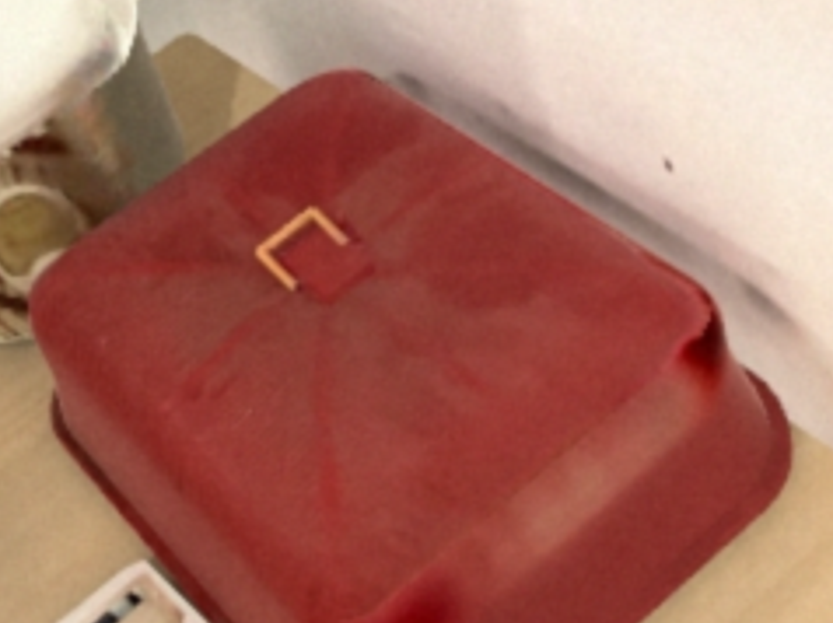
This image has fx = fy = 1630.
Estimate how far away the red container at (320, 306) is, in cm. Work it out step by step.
Real span ≈ 34.1 cm
Edge pixels: (182, 584), (607, 224)
Span in pixels = √((607 − 182)² + (584 − 224)²) = 557 px
Distance = focal length × real span / span in pixels = 1630 × 34.1 / 557 = 99.8 cm
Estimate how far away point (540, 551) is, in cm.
86.7
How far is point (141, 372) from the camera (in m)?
0.97
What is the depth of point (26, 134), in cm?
107.0
